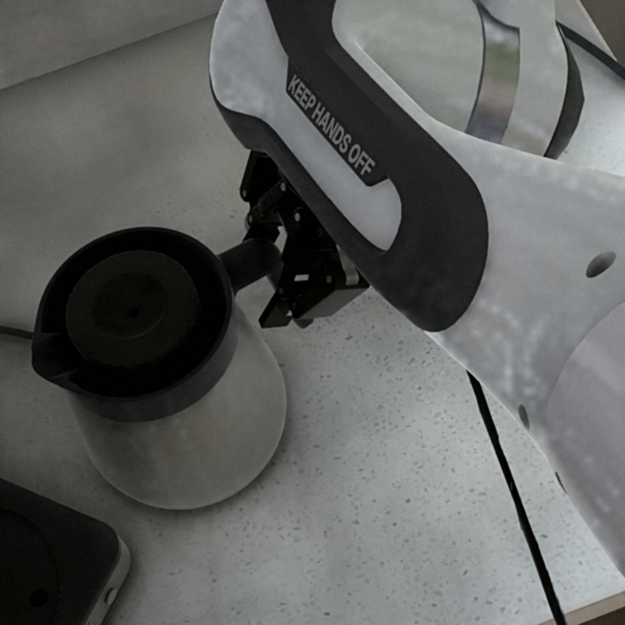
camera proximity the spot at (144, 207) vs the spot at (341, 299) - The spot at (341, 299).
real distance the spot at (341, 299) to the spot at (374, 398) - 189 millimetres.
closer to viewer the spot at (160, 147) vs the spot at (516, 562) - The spot at (516, 562).
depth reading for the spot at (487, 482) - 945 millimetres.
